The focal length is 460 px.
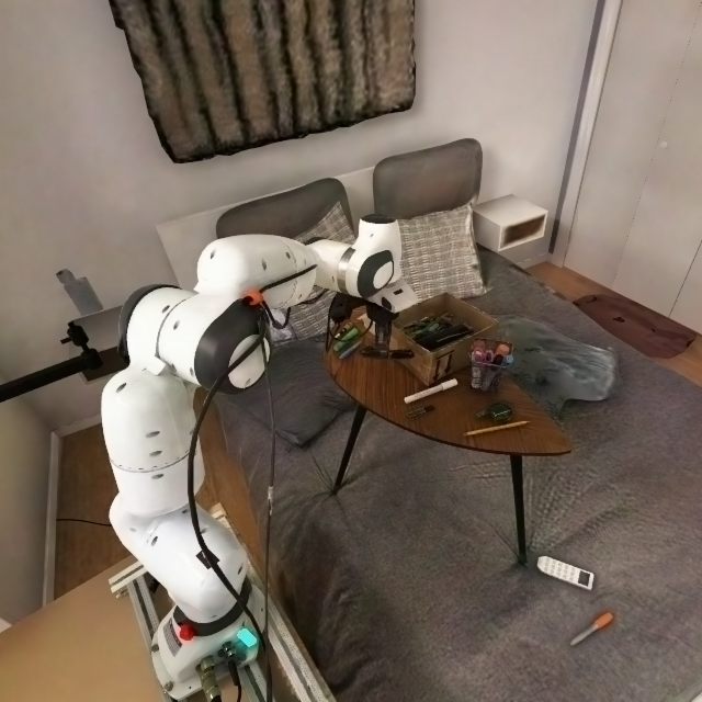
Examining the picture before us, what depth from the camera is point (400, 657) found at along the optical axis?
3.719ft

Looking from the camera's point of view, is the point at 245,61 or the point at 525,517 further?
the point at 245,61

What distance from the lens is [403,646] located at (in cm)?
114.7

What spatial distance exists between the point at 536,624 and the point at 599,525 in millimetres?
350

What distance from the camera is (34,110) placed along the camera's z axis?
5.404ft

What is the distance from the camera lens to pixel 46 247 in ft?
6.269

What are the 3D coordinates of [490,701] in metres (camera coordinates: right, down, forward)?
(0.318, 0.798, 1.041)

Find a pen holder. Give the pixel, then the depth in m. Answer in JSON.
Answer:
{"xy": [489, 389], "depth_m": 1.135}

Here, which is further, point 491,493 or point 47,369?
point 491,493

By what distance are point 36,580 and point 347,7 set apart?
8.357ft

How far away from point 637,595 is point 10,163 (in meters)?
2.470

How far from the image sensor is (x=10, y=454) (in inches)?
75.17

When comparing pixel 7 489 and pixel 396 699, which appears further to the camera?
pixel 7 489

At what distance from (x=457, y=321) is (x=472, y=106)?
5.298 ft

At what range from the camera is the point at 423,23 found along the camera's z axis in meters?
2.025

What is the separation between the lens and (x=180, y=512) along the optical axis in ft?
2.212

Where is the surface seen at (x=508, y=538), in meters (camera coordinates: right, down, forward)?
(0.462, 0.549, 1.342)

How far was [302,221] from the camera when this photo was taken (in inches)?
79.71
